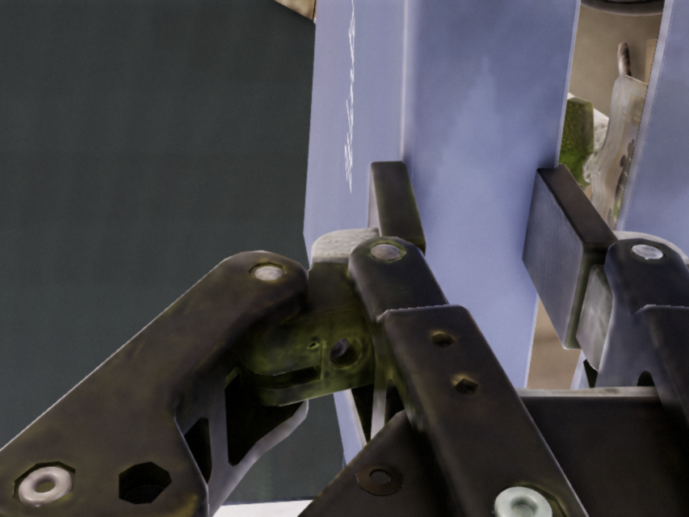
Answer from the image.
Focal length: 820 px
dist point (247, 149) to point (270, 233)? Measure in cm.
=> 13.2
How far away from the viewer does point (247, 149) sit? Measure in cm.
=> 107.6
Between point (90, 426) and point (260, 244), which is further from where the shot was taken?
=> point (260, 244)
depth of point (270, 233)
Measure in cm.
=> 114.7
